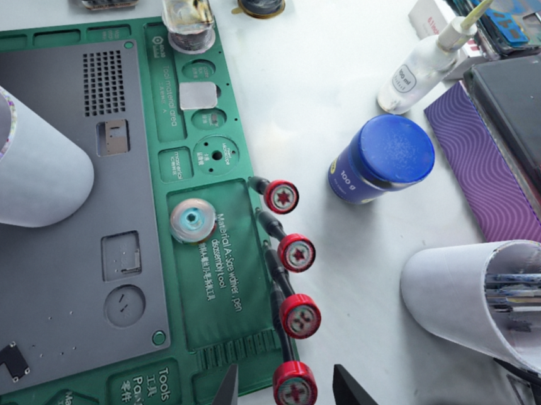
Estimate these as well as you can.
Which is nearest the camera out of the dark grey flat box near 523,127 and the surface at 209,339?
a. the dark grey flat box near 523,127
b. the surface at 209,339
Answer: b
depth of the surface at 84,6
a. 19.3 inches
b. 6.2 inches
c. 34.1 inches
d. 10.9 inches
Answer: d
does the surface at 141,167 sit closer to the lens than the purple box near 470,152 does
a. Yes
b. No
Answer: a
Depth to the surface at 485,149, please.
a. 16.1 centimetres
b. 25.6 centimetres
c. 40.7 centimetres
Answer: b
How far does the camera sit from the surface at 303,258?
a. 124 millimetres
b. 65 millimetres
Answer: a
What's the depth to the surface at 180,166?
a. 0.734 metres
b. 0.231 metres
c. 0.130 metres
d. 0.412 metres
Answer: b
